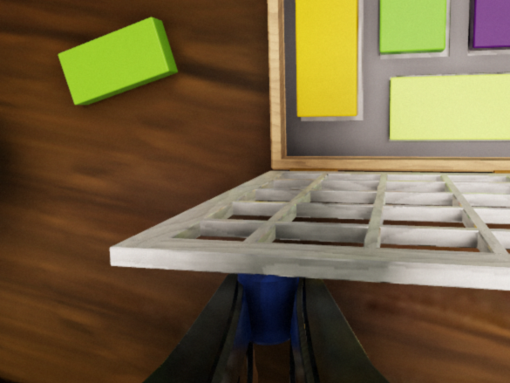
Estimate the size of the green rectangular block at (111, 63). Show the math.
True size ≈ 5.7 cm
Edge pixels: (66, 80), (168, 43)
Apparent size = √((168 − 66)² + (80 − 43)²) = 109 px
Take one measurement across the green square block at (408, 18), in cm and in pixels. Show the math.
True size ≈ 2.7 cm
Edge pixels: (380, 18), (446, 18)
Apparent size = 446 − 380 = 66 px
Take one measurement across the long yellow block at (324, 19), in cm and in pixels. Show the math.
True size ≈ 2.8 cm
Edge pixels: (295, 19), (358, 19)
Apparent size = 358 − 295 = 63 px
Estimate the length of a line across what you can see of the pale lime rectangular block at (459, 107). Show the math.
True size ≈ 2.7 cm
Edge pixels: (459, 75), (459, 139)
Apparent size = 139 − 75 = 64 px
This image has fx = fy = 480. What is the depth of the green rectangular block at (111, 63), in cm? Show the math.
Depth = focal length × true size / apparent size = 480 × 5.7 / 109 = 25.1 cm
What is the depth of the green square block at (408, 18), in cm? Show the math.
Depth = focal length × true size / apparent size = 480 × 2.7 / 66 = 19.6 cm
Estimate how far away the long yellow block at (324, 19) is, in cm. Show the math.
Depth = focal length × true size / apparent size = 480 × 2.8 / 63 = 21.3 cm
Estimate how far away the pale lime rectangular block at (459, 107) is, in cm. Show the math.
Depth = focal length × true size / apparent size = 480 × 2.7 / 64 = 20.2 cm
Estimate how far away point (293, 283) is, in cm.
9.2
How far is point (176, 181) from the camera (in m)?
0.252
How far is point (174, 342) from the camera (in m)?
0.266
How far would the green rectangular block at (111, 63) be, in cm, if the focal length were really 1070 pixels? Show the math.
Depth = focal length × true size / apparent size = 1070 × 5.7 / 109 = 56.0 cm
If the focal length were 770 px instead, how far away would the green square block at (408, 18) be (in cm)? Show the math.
Depth = focal length × true size / apparent size = 770 × 2.7 / 66 = 31.5 cm
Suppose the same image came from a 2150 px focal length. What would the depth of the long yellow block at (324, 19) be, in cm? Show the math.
Depth = focal length × true size / apparent size = 2150 × 2.8 / 63 = 95.6 cm
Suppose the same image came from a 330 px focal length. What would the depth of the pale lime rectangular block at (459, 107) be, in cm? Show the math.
Depth = focal length × true size / apparent size = 330 × 2.7 / 64 = 13.9 cm
